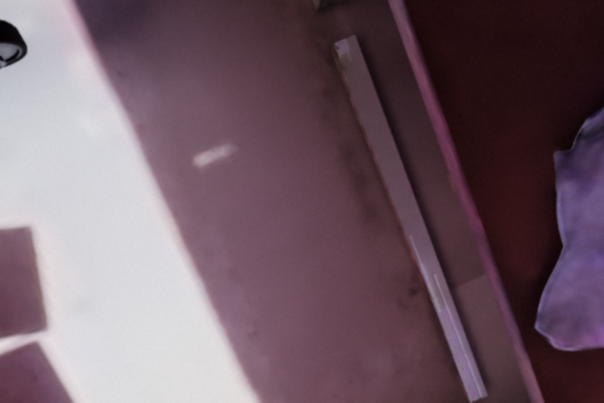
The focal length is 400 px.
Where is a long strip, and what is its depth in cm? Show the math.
Pixel: (418, 243)
Opposite edges: (342, 40), (481, 399)
Apparent size = sqrt((481 - 342)**2 + (399 - 40)**2) = 385 px
Real size ~ 101.1 cm
Distance from the camera = focal length * real size / apparent size = 400 * 101.1 / 385 = 105.0 cm
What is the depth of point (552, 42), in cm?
21.5
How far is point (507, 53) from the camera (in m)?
0.211
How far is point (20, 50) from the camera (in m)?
0.816
